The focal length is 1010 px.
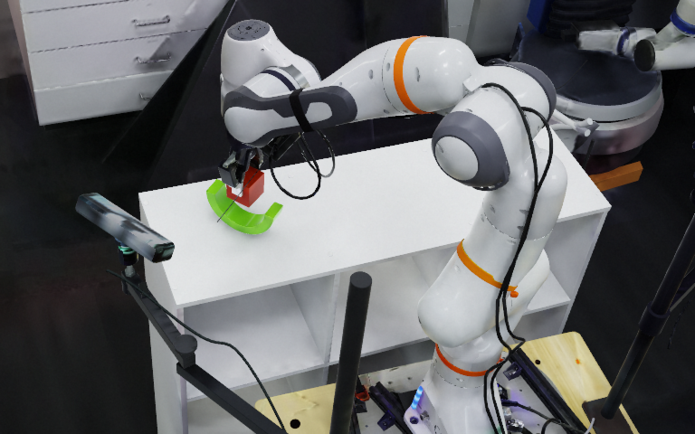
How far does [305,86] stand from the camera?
1614 millimetres

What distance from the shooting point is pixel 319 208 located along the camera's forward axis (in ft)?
6.587

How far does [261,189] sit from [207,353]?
0.415 m

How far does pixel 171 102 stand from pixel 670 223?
5.597 feet

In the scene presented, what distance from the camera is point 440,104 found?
4.623 ft

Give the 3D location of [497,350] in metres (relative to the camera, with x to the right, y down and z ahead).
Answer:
(0.247, 0.220, 1.673)

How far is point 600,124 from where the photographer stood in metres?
3.280

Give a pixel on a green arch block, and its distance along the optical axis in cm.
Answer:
[245,223], 193.1 cm

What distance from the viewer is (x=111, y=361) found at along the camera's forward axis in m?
2.804

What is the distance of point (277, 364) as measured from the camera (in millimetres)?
2098

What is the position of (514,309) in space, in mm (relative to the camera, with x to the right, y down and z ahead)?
(266, 148, 1614)

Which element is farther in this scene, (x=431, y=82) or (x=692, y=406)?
(x=692, y=406)

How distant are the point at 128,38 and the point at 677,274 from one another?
2071mm

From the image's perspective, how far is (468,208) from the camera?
6.720ft

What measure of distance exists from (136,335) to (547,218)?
68.09 inches

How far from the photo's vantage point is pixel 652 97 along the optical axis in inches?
130.36

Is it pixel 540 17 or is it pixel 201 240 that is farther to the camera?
pixel 540 17
